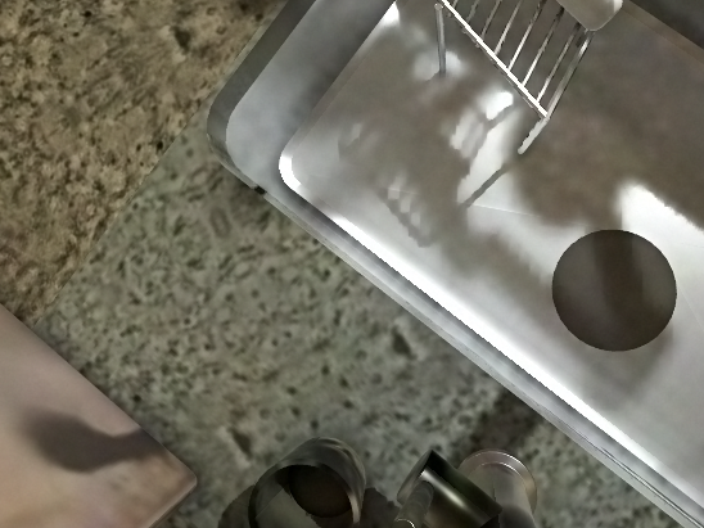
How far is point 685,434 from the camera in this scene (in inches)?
23.94

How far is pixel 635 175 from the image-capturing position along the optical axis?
60.4 cm

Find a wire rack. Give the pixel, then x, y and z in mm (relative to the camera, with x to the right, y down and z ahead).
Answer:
[488,53], at (94, -145, 443)

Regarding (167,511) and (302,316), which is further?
(302,316)

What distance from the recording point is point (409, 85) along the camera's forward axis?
0.632 metres

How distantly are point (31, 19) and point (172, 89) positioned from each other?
0.115 metres

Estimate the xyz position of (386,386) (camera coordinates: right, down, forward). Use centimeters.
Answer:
(2.2, 7.4, 42.9)

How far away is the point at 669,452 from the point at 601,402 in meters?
0.071

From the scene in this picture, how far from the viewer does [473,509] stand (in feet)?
1.109

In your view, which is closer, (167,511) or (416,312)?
(167,511)

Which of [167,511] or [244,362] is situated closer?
[167,511]

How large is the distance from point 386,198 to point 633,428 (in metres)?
0.304

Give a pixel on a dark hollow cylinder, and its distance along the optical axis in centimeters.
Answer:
(329, 493), 43.1 centimeters

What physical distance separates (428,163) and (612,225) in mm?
179

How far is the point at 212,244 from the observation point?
1.453 ft

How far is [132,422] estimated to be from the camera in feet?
1.478

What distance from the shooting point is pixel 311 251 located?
0.433 meters

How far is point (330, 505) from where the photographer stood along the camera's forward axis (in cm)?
43.1

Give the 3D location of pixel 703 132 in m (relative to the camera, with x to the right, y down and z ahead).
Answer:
(0.323, -0.121, 0.593)
